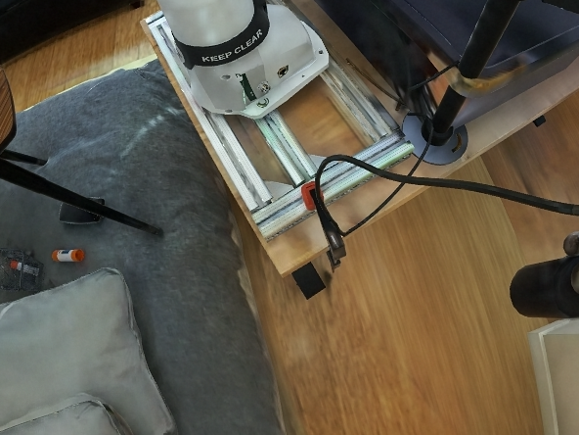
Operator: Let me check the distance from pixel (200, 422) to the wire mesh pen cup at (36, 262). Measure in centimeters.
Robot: 53.7
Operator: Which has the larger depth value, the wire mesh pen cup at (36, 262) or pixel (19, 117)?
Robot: pixel (19, 117)
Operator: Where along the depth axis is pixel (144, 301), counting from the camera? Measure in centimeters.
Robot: 78.6
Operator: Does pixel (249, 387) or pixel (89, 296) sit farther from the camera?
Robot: pixel (249, 387)
